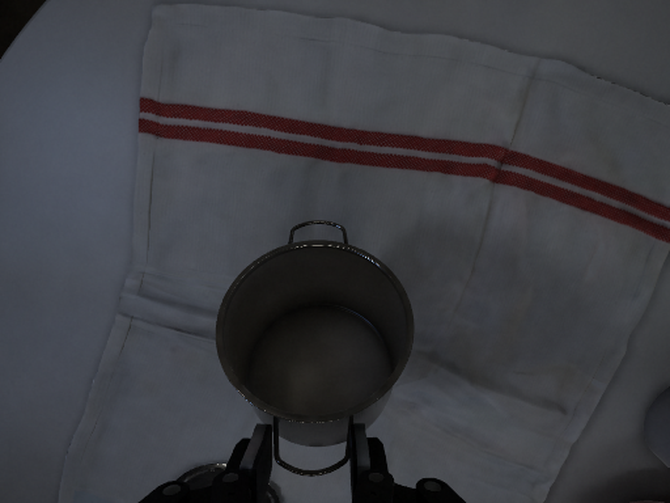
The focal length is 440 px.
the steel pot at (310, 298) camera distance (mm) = 288
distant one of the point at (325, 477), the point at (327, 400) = point at (325, 477)
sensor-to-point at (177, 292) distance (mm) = 332
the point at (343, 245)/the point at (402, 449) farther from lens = point at (402, 449)
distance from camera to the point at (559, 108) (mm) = 303
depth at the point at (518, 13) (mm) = 290
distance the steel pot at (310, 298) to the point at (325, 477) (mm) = 182
